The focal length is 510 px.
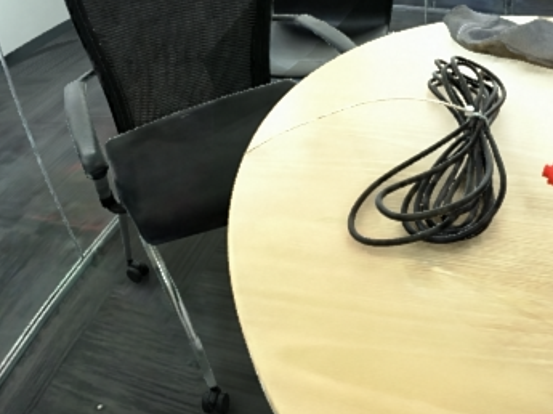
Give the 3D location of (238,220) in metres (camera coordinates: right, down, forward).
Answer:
(-0.029, 0.010, 0.390)

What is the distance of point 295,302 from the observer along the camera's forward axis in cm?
31.6

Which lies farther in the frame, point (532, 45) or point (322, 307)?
point (532, 45)

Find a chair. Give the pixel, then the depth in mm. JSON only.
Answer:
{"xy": [181, 145], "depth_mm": 996}

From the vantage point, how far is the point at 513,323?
27.6 cm

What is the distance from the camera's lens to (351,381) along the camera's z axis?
0.868 ft

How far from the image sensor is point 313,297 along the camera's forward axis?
31.7 cm

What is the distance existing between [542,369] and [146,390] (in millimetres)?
1066

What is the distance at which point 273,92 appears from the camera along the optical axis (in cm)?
114.2

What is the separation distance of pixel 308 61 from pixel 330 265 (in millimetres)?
1180

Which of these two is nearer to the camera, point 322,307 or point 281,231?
point 322,307

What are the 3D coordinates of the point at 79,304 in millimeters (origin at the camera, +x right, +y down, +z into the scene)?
(-584, 271, 1404)

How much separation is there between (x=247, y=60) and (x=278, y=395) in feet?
3.392

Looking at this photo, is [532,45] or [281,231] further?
[532,45]

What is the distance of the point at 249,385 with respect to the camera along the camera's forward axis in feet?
3.676

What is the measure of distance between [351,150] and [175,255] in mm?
1147

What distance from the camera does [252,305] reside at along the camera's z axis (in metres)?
0.319

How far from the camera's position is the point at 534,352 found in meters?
0.257
